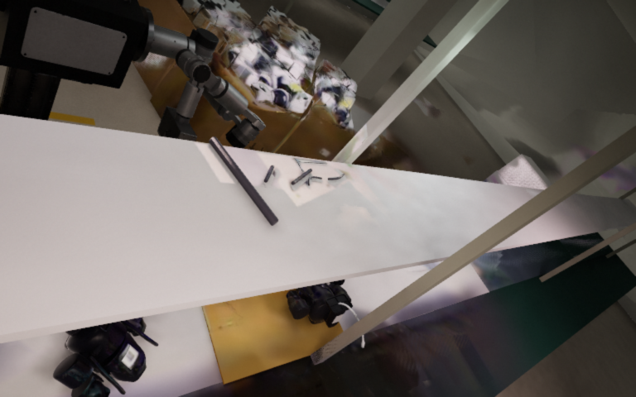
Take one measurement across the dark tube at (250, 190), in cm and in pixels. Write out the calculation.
Physical size ≈ 23.0 cm
Edge pixels: (211, 137), (275, 223)
Size in pixels = √((275 - 211)² + (223 - 137)²) = 107 px
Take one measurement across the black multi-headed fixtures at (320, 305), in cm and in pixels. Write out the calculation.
Physical size ≈ 19.3 cm
Edge pixels: (290, 313), (350, 299)
Size in pixels = √((350 - 290)² + (313 - 299)²) = 62 px
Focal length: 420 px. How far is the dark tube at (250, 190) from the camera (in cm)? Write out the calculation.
Distance = focal length · physical size / size in pixels = 420 · 23.0 / 107 = 90.3 cm
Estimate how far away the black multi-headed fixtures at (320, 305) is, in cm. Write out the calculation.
Distance = focal length · physical size / size in pixels = 420 · 19.3 / 62 = 130.7 cm
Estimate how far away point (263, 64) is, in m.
2.511
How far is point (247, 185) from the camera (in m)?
0.839
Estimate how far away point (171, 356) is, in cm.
103.7
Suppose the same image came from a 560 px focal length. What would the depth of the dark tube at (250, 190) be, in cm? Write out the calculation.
Distance = focal length · physical size / size in pixels = 560 · 23.0 / 107 = 120.4 cm
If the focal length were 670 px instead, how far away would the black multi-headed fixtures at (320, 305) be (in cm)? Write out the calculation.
Distance = focal length · physical size / size in pixels = 670 · 19.3 / 62 = 208.6 cm
